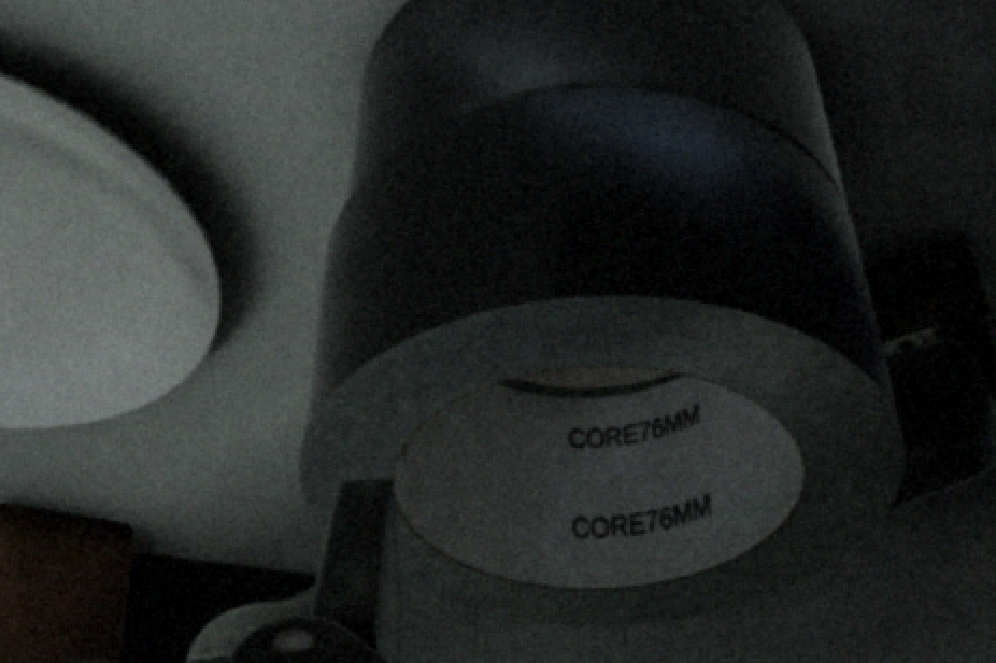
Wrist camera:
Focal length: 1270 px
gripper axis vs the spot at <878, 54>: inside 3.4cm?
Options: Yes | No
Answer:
No
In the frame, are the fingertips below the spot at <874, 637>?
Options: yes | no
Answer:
no
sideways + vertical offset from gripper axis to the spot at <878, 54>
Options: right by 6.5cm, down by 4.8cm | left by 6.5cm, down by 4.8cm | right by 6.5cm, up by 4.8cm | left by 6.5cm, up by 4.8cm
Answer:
right by 6.5cm, up by 4.8cm
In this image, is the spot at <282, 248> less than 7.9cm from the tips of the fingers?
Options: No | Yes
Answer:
No
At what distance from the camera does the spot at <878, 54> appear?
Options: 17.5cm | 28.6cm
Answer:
28.6cm
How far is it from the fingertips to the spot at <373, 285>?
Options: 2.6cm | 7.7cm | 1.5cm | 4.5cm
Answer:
7.7cm
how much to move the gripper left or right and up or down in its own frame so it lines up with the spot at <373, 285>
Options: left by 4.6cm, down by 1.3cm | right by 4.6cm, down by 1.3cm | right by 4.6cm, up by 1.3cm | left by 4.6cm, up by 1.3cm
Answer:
left by 4.6cm, up by 1.3cm
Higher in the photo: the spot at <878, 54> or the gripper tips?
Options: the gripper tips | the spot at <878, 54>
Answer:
the spot at <878, 54>
